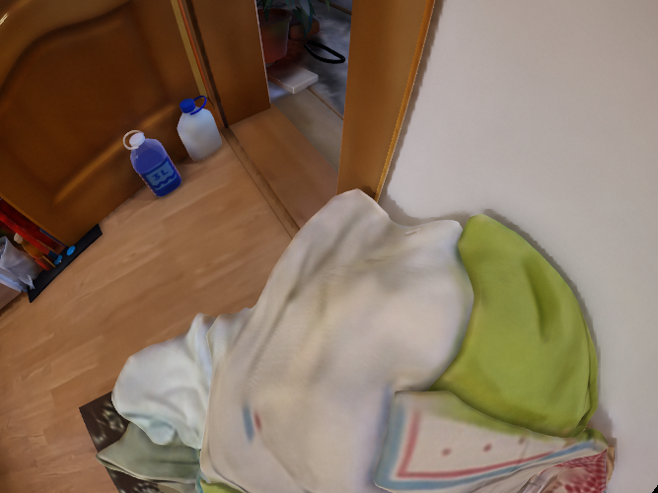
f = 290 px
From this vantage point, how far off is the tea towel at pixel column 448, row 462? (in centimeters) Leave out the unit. 13.3
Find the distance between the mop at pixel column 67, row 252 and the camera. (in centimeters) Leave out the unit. 84.1
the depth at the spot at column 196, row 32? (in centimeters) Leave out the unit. 70.4
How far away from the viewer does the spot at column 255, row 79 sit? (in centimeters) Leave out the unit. 99.9
